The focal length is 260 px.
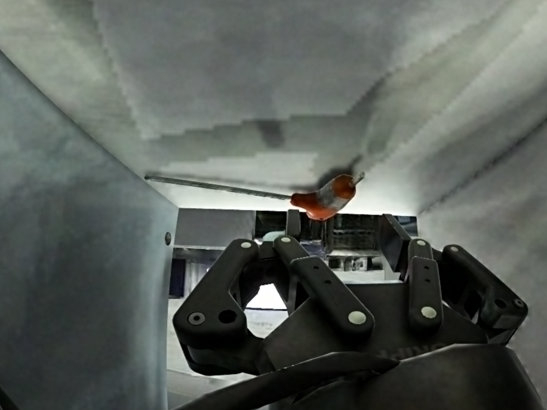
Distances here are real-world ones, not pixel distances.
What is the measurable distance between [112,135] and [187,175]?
75mm

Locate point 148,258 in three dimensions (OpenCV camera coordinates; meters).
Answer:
(-0.123, 0.052, 0.232)

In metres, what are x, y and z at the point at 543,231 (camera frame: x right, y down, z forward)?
(0.152, 0.014, 0.089)

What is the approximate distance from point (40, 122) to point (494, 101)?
0.240 meters

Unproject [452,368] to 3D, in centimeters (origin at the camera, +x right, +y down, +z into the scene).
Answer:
(3.1, 2.8, 3.1)

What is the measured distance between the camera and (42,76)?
0.281 feet

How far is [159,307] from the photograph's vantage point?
0.811 feet

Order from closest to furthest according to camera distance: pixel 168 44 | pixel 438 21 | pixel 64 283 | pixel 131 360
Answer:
pixel 438 21 → pixel 168 44 → pixel 64 283 → pixel 131 360

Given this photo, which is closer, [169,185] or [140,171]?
[140,171]

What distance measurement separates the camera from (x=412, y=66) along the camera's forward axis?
0.085 m

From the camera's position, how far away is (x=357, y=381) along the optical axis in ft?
0.124

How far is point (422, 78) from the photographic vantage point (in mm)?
90

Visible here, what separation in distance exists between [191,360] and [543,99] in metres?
0.199

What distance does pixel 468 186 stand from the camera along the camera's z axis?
173mm

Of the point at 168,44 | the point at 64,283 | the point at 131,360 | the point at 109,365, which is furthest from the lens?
the point at 131,360

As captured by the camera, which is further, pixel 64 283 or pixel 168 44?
pixel 64 283

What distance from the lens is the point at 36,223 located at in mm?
103

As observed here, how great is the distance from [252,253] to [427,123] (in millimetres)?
113

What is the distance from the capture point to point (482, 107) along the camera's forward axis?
9.5 cm

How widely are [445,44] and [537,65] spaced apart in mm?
50

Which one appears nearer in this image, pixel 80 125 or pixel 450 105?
pixel 450 105

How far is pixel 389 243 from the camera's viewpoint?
5.63 inches

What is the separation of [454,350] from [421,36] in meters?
0.098
